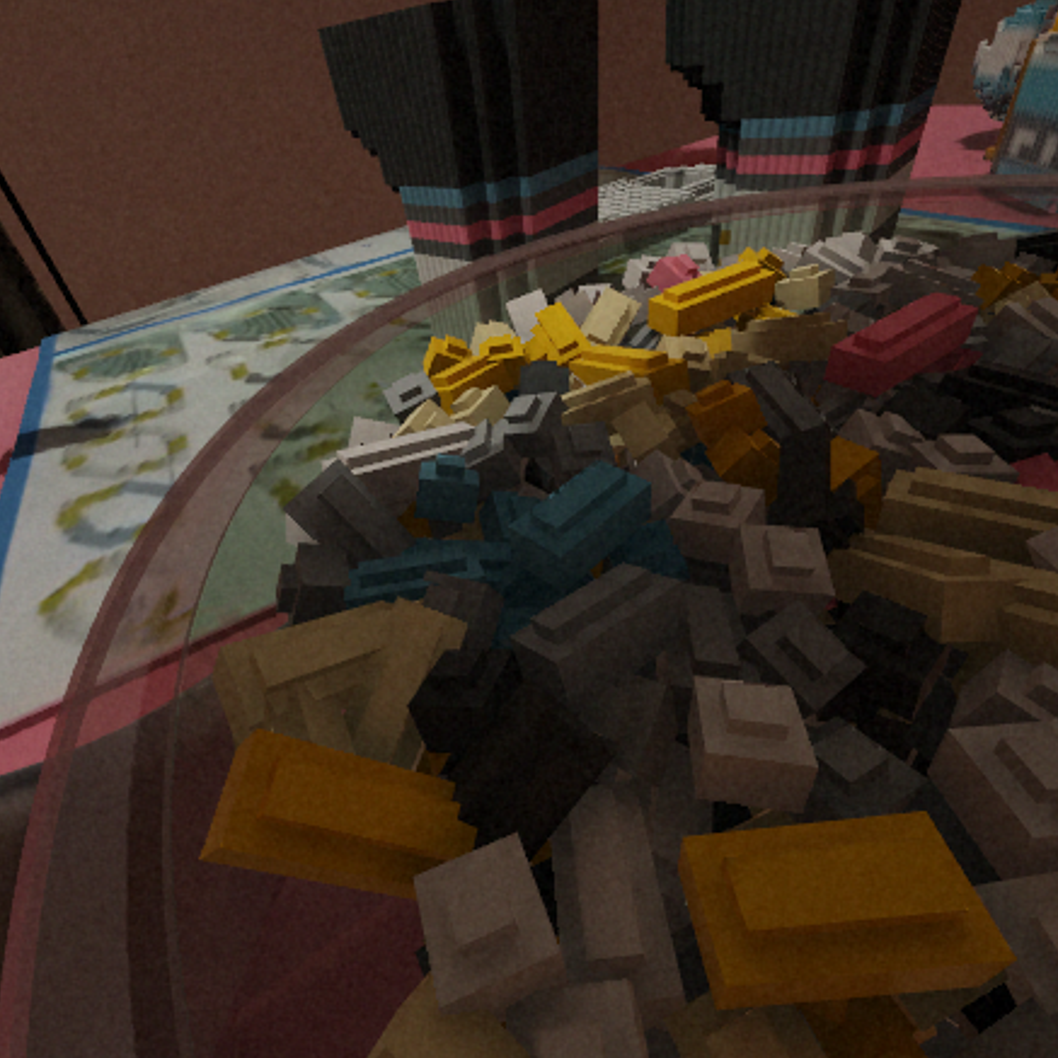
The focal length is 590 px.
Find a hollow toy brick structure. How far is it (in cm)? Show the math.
Location: (497, 129)
Edges: (370, 155), (597, 102)
Apparent size = sqrt((597 - 370)^2 + (155 - 102)^2) = 233 px
Real size: about 6.9 cm
Depth = focal length * real size / apparent size = 590 * 6.9 / 233 = 17.5 cm
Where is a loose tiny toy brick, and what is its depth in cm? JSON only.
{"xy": [899, 913], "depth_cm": 2.8}
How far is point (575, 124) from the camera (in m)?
0.170
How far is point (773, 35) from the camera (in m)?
0.168
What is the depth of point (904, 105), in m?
0.168
